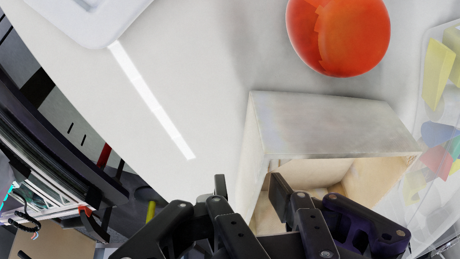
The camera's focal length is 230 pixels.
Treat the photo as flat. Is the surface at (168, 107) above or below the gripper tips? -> Above
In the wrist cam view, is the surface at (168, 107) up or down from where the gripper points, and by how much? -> 2.2 in up
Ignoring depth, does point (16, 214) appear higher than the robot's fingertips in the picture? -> No
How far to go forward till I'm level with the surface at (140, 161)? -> About 2.2 in
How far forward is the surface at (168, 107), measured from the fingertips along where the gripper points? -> About 0.9 in
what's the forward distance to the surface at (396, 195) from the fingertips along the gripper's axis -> About 4.0 in
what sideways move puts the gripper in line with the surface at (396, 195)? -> 11.6 in to the right
